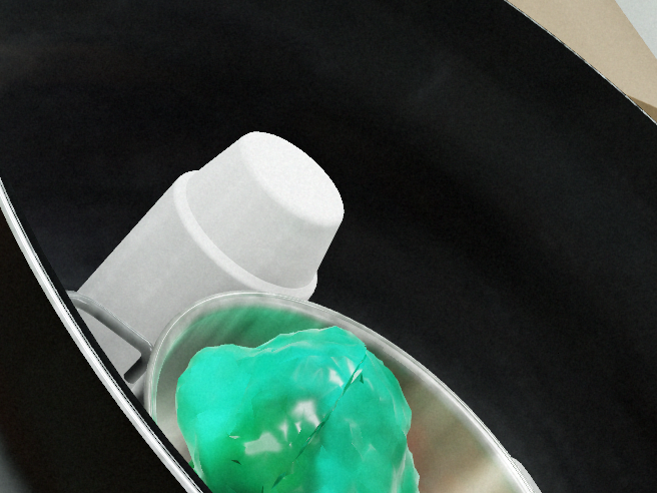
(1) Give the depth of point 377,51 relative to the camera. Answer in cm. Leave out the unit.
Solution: 37.3
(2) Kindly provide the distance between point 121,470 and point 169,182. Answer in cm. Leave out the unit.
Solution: 21.4
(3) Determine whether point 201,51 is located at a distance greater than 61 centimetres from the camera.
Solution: nope
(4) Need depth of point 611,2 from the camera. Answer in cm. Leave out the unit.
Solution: 213.6
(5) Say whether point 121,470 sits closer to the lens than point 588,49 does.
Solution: yep
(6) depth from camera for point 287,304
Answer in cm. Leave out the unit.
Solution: 27.4
